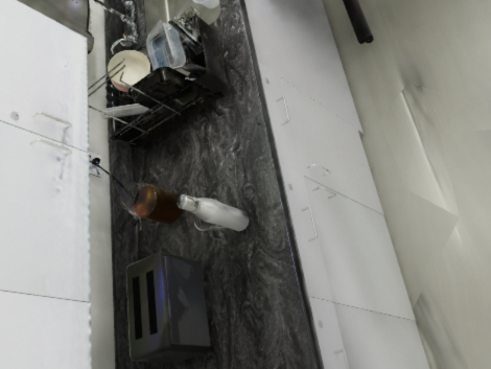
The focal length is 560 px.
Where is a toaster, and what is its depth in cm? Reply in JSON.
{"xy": [156, 337], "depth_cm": 149.7}
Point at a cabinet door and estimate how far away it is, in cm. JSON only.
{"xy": [322, 83], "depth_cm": 235.7}
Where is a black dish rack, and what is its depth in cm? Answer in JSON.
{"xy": [154, 122], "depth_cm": 201.7}
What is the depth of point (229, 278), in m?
1.63
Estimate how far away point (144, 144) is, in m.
2.10
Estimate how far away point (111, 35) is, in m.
2.37
